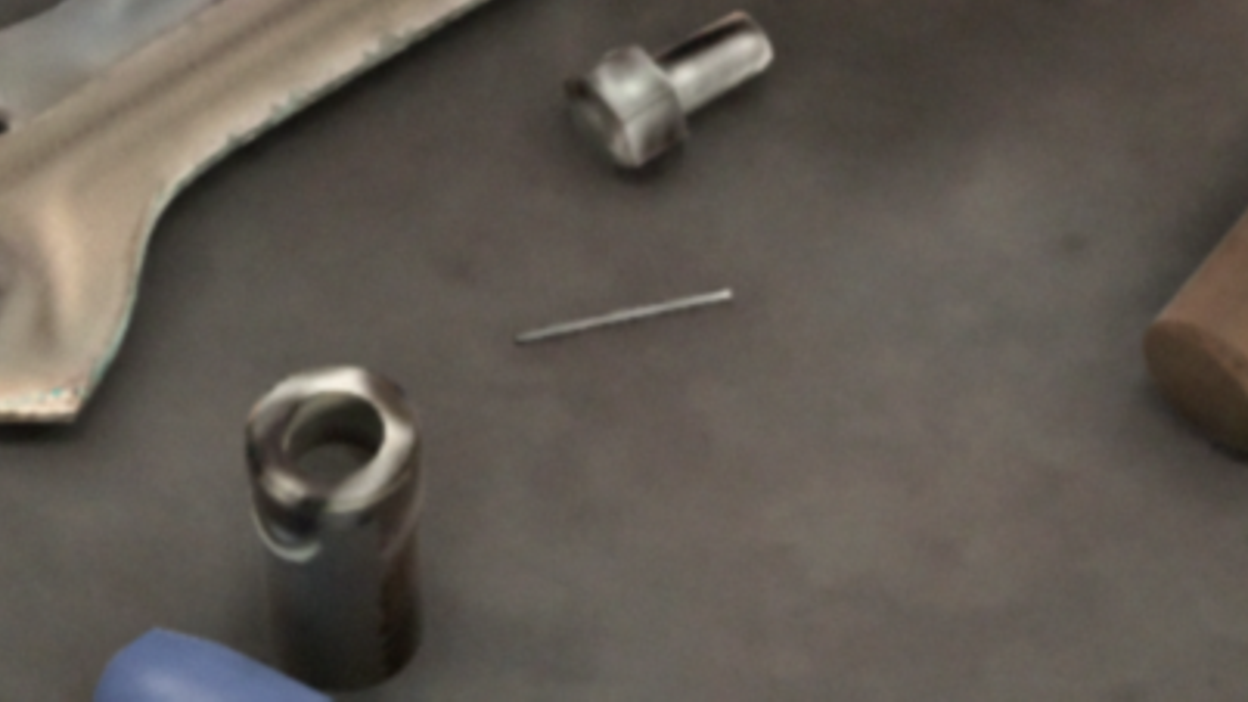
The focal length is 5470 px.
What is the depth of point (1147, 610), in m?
0.703
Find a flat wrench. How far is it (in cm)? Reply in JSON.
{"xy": [262, 54], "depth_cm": 75.1}
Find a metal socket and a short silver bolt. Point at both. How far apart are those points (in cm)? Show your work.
Metal socket: pixel (299, 461), depth ≈ 68.1 cm
Short silver bolt: pixel (641, 104), depth ≈ 73.8 cm
Difference across the image ≈ 6.2 cm
Depth difference = 73.8 − 68.1 = 5.7 cm
Distance = √(difference across the image² + depth difference²) = √(6.2² + 5.7²) = 8.4 cm
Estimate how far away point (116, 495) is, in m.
0.718
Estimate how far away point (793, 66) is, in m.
0.759
